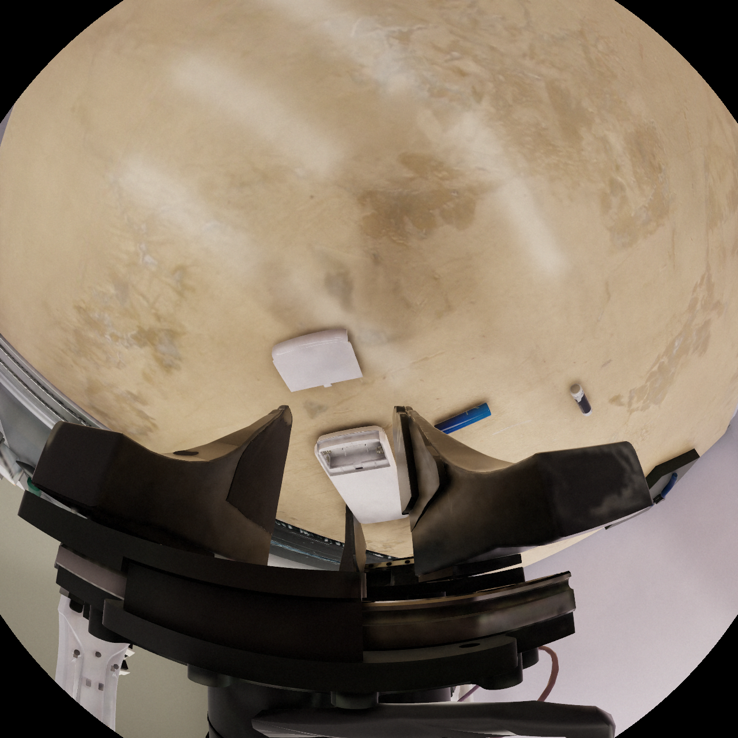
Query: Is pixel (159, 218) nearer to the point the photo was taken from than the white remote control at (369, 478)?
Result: Yes.
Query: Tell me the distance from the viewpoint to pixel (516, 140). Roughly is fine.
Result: I'd estimate 11 centimetres.
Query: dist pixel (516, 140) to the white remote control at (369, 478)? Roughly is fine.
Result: approx 25 centimetres
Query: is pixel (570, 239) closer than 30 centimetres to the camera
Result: Yes.
